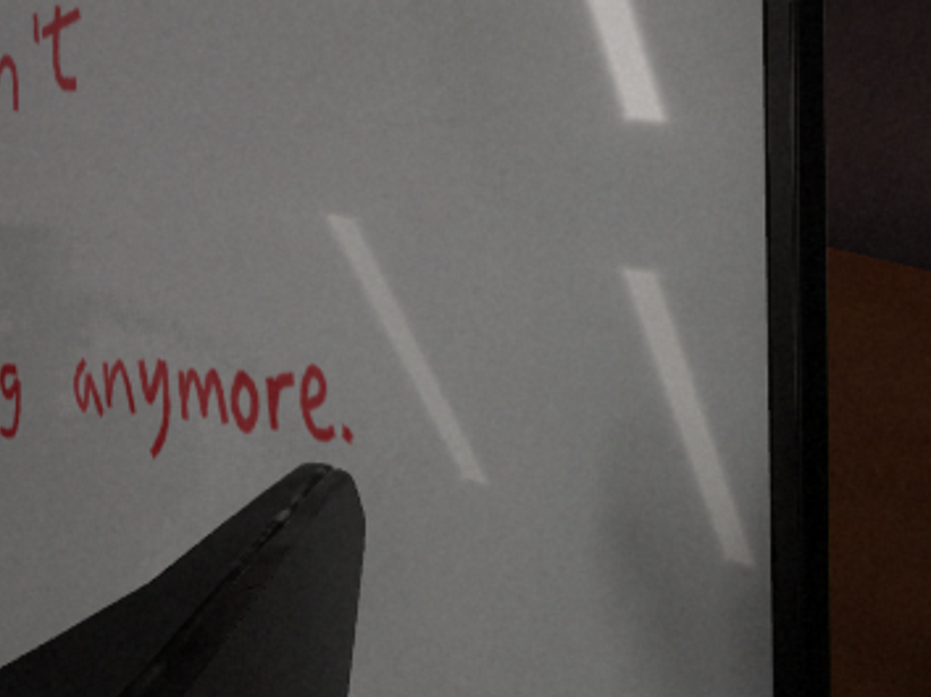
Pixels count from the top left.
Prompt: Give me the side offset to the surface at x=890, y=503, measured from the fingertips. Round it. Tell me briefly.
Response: Roughly 6 centimeters right.

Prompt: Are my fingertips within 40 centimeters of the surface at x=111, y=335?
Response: Yes

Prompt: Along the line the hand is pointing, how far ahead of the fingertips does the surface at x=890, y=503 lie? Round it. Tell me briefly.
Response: That'd be 8 centimeters.

